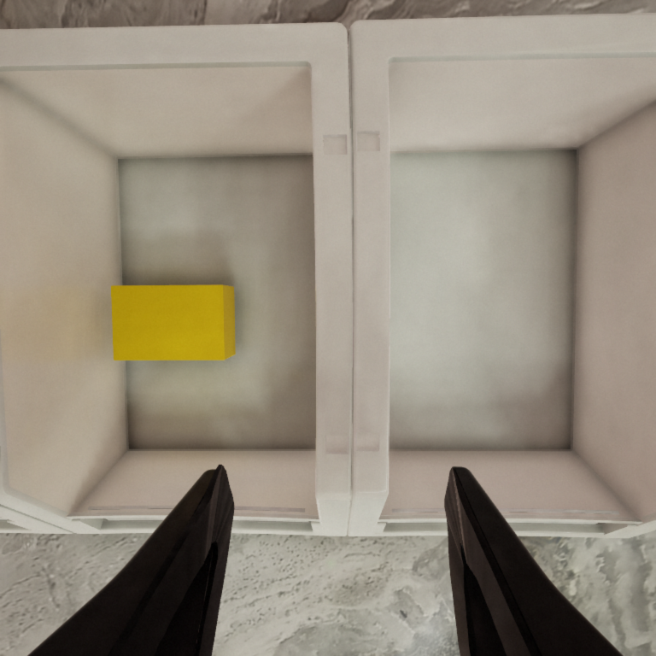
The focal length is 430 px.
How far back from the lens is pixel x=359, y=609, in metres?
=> 0.22
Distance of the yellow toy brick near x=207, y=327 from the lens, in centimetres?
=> 18
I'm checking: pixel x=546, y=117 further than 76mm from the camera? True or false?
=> true
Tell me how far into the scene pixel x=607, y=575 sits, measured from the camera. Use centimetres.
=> 21
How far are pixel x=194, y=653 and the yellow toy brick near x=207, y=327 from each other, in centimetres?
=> 12
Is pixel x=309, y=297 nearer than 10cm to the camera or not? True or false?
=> false
